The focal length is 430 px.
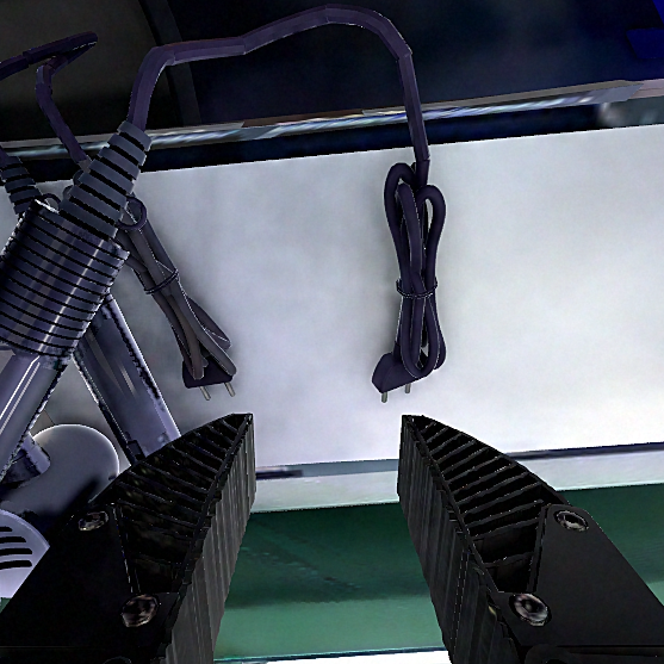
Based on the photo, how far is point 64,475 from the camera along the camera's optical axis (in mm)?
272

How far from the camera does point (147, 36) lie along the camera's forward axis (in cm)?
57.2

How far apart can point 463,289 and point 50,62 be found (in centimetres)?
26.2

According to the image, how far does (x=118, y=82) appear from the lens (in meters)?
0.596

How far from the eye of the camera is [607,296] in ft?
0.933

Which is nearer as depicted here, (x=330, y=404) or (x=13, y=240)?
(x=13, y=240)

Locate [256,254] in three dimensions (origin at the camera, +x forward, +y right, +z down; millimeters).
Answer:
(257, -44, -45)

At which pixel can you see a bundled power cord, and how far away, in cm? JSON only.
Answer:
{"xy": [159, 268], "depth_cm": 23.7}

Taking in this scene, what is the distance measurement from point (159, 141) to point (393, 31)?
0.122 metres

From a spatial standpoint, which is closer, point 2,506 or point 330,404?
point 2,506

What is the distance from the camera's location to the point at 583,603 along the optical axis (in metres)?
0.063

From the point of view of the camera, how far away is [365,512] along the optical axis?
0.420m

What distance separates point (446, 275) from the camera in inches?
10.66

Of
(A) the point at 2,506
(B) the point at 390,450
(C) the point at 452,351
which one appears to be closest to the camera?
(A) the point at 2,506

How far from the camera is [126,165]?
14.6cm

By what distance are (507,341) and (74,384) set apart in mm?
305

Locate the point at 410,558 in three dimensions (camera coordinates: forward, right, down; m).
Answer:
(0.473, 0.087, 0.251)

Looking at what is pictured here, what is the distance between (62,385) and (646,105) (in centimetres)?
38.8
